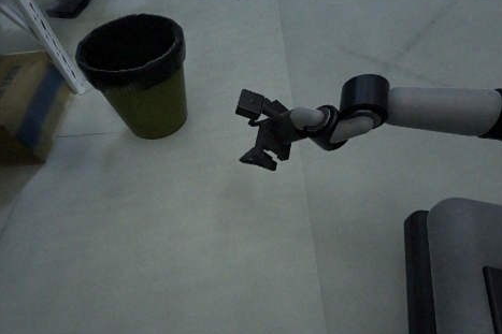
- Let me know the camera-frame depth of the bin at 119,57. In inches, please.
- 32.8 in.
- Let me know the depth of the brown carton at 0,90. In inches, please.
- 31.9 in.
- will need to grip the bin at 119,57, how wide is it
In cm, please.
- 26.0 cm.
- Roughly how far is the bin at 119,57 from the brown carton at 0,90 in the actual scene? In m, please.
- 0.365 m.
